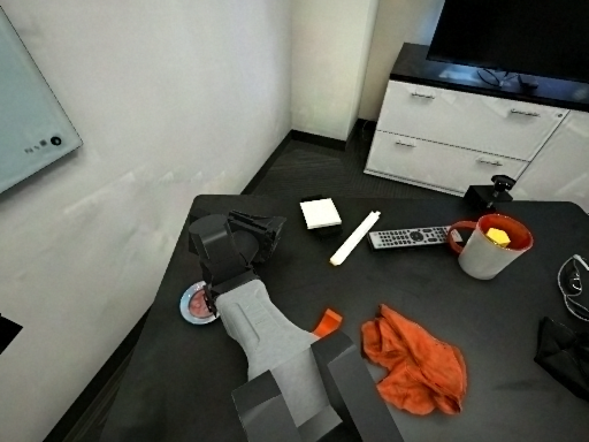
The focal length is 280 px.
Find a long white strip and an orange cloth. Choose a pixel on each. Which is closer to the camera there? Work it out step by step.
Long white strip: at (360, 233), depth: about 65.2 cm
Orange cloth: at (443, 370), depth: about 42.1 cm
Depths: 42.1 < 65.2
Answer: orange cloth
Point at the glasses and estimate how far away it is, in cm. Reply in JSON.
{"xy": [568, 283], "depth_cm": 56.7}
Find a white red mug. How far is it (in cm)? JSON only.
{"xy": [481, 266], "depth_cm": 54.8}
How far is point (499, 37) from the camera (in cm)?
144.6
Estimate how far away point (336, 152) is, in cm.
235.0
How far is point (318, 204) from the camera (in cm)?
66.9
